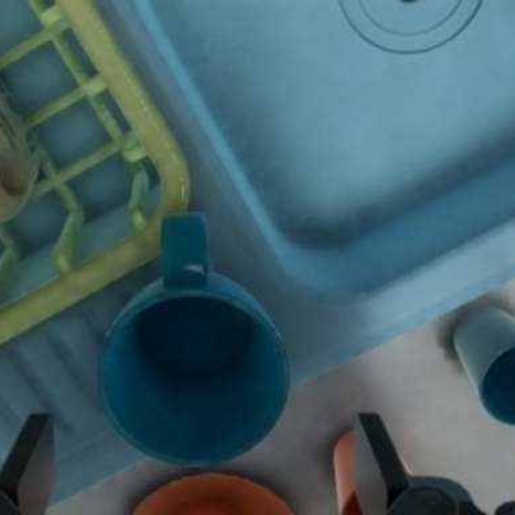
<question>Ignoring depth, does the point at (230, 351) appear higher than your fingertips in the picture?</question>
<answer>Yes.</answer>
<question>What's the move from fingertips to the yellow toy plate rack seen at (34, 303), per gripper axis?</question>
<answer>5.8 centimeters to the left, 1.8 centimeters up, 5.4 centimeters forward.</answer>
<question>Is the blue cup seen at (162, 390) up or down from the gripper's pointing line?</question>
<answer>Down.</answer>
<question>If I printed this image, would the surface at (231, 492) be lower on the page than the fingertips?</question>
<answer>Yes.</answer>
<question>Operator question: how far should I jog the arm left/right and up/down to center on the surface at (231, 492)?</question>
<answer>1.3 centimeters to the right, 12.6 centimeters down.</answer>
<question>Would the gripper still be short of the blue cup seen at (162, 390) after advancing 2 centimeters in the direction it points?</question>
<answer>Yes.</answer>
